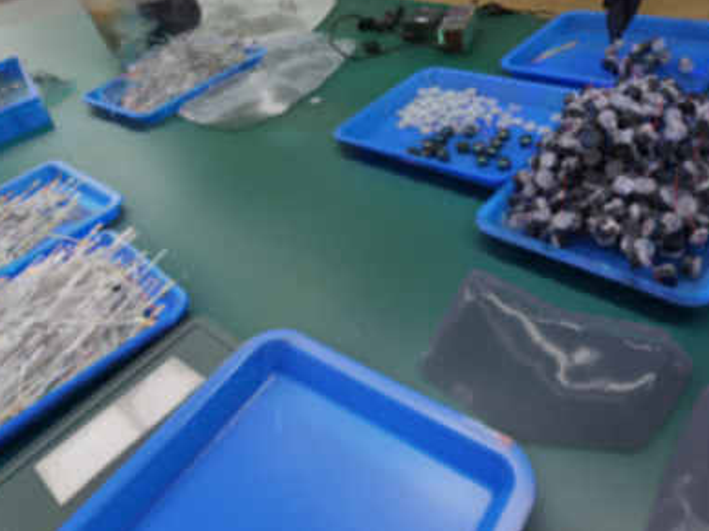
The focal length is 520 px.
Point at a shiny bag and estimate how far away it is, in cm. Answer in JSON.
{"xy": [515, 367], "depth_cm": 44.7}
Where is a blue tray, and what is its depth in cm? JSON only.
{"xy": [380, 136], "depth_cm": 81.8}
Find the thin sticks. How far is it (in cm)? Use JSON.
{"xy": [10, 224], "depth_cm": 76.1}
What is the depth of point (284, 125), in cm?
90.6
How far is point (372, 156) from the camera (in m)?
0.782
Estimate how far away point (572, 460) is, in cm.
40.2
